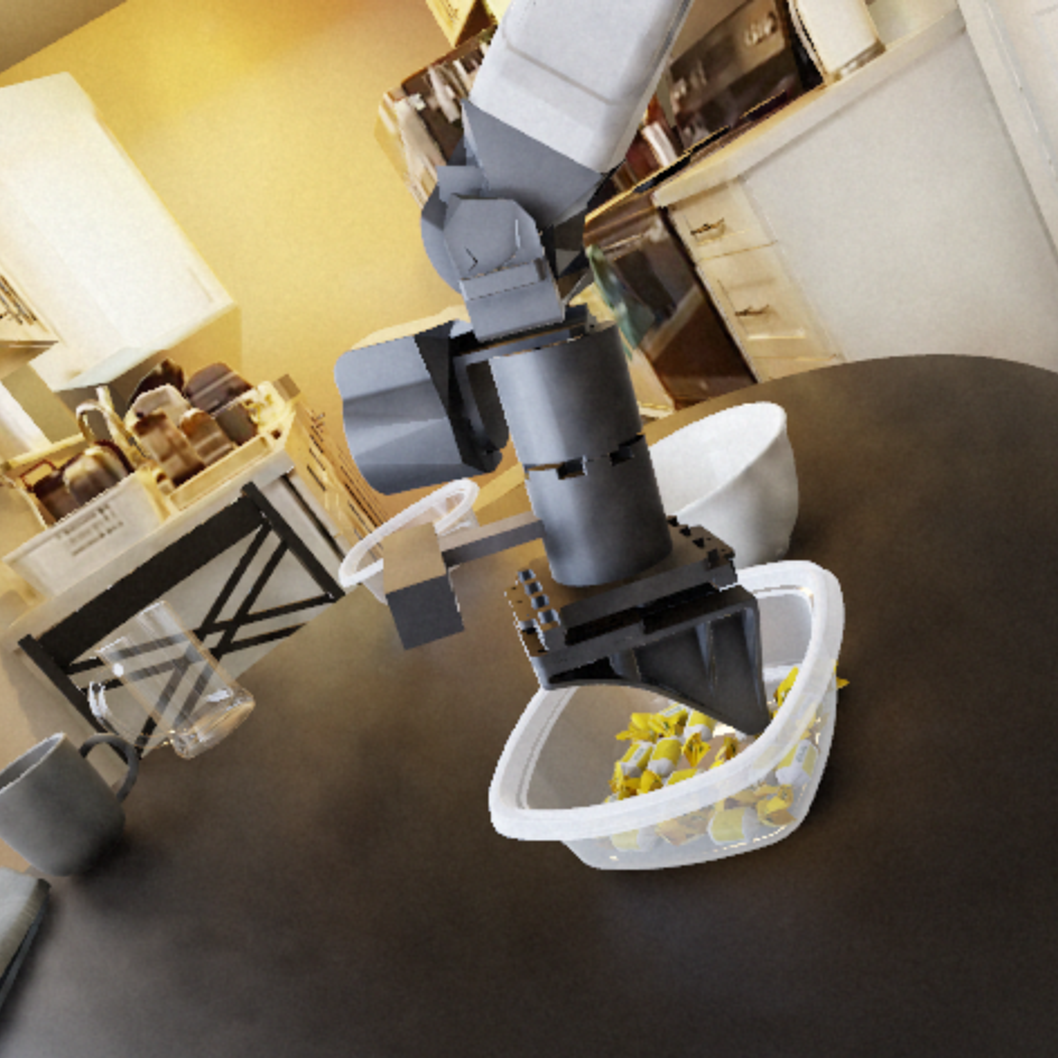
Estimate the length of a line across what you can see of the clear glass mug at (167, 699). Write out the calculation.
True size ≈ 15.8 cm
Edge pixels: (109, 636), (210, 747)
Size in the image = √((210 - 109)² + (747 - 636)²) = 150 px
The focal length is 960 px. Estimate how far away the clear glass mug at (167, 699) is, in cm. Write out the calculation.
Distance = focal length × true size / size in the image = 960 × 15.8 / 150 = 101.1 cm
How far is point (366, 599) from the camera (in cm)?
114.1
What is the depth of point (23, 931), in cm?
77.8
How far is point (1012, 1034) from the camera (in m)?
0.29
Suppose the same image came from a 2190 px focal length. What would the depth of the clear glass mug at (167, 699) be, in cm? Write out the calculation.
Distance = focal length × true size / size in the image = 2190 × 15.8 / 150 = 230.7 cm
